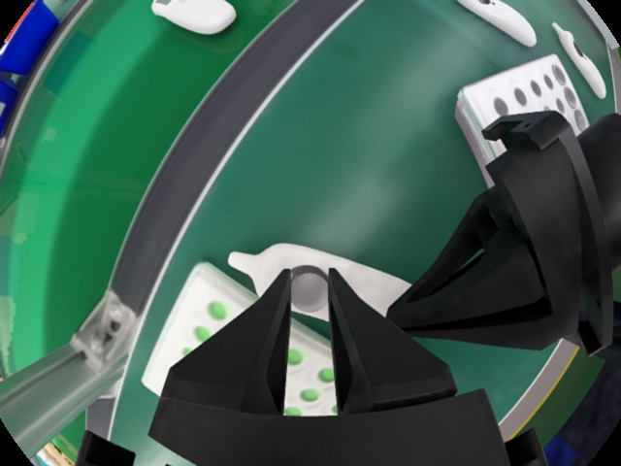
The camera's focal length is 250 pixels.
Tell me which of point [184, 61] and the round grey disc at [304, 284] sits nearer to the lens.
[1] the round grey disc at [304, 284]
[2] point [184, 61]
1
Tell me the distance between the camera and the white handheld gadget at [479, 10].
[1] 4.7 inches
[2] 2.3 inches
1
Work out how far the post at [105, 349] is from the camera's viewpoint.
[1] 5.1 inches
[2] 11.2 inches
1
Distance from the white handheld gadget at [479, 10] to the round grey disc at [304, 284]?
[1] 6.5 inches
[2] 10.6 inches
2
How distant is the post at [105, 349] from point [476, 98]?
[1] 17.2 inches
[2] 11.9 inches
2
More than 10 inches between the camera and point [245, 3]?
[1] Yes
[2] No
2
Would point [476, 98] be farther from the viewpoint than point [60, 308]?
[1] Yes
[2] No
2
